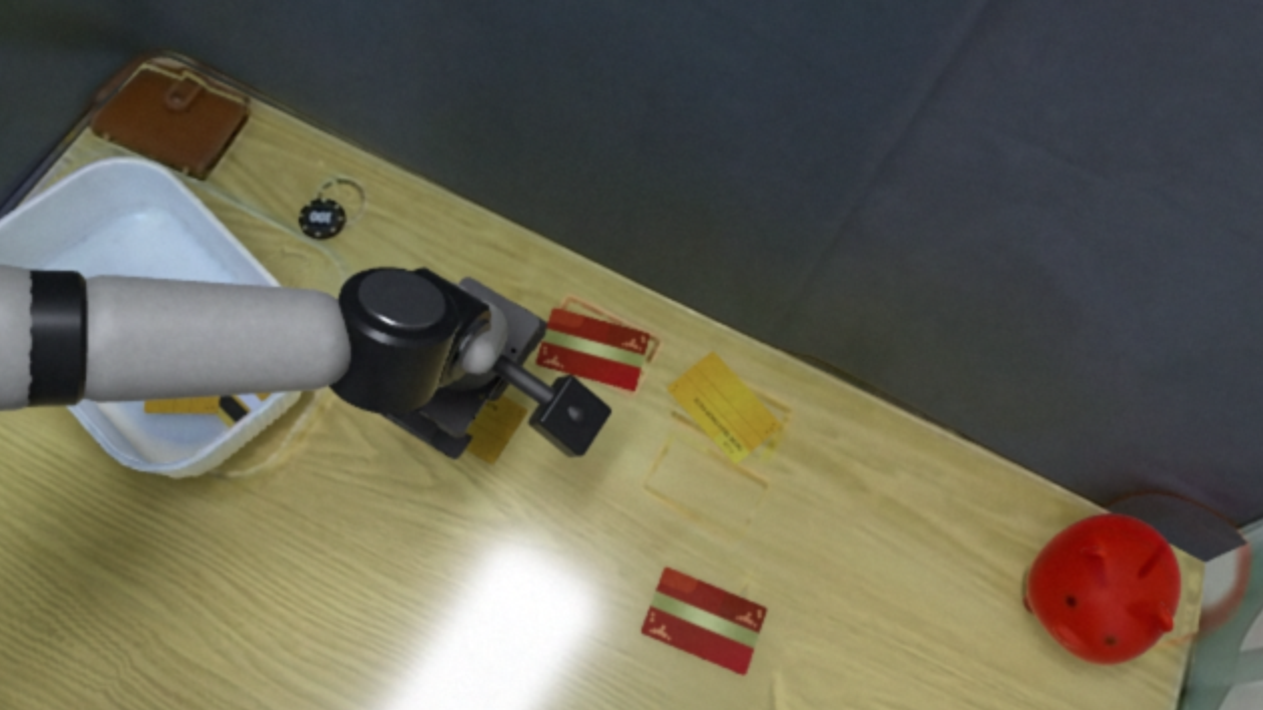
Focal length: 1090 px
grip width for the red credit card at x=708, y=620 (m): 0.05
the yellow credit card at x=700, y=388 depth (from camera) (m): 0.92
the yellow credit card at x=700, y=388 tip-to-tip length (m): 0.09
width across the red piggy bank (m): 0.11
